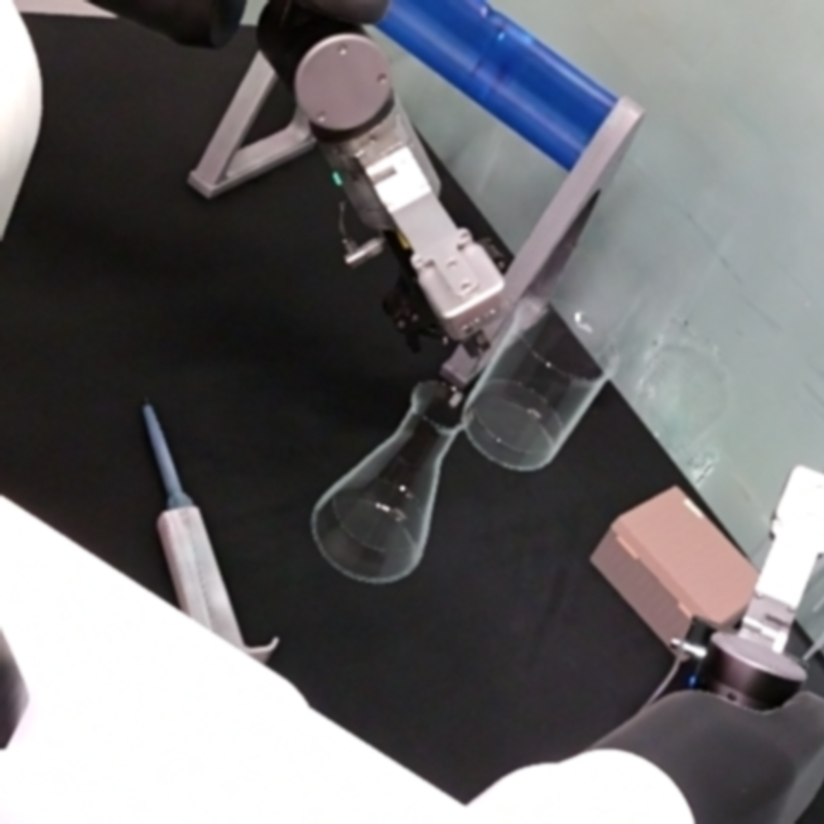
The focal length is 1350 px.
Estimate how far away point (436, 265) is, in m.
0.772
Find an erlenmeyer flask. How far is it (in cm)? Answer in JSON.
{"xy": [399, 486], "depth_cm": 93.1}
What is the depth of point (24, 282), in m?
1.025
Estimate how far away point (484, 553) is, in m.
1.048
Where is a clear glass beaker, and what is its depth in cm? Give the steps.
Position in the image: (534, 400)
Opposite edges: (482, 452), (586, 313)
Size in pixels = √((586 - 482)² + (452 - 313)²) = 174 px
Real size ≈ 14.5 cm
Depth = focal length × real size / size in pixels = 1350 × 14.5 / 174 = 112.5 cm
